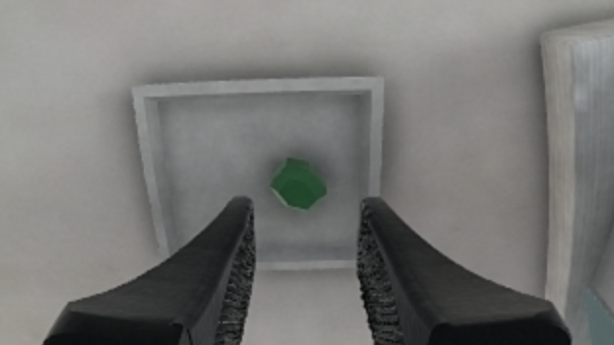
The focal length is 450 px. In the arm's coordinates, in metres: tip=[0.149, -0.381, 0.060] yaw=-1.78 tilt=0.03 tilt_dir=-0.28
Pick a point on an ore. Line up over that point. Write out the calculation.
Ore: at (292, 178)
Spot straight below the gripper: (306, 188)
Gap right in the image ≈ -0.005 m
Gap up in the image ≈ 0.003 m
Image right, in the arm's axes = (cos(yaw), sin(yaw)) = (cos(-1.78), sin(-1.78)) = (-0.208, -0.978)
Image up, in the arm's axes = (-sin(yaw), cos(yaw)) = (0.978, -0.208)
Move = gap right · image right + gap up · image up = -0.005 · (-0.208, -0.978) + 0.003 · (0.978, -0.208) = (0.004, 0.004) m
Goal = tip + move = (0.149, -0.381) + (0.004, 0.004) = (0.153, -0.377) m
Length of the move = √(0.004² + 0.004²) = 0.006 m
Lined up to begin with (within 0.02 m)? 0.006 < 0.02, so yes
